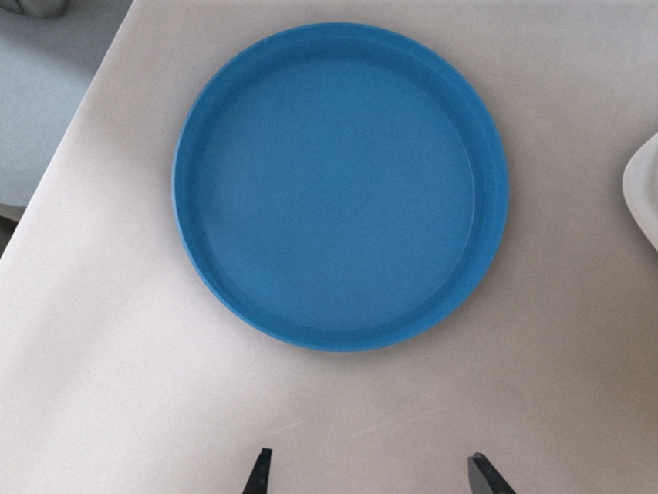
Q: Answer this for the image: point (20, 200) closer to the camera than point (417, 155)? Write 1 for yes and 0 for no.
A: 0
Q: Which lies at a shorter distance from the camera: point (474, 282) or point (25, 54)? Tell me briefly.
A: Point (474, 282) is nearer the lens.
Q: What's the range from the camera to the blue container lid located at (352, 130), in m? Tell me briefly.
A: Roughly 0.172 m from the viewpoint.
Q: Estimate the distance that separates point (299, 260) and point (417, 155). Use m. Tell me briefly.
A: Around 0.069 m.
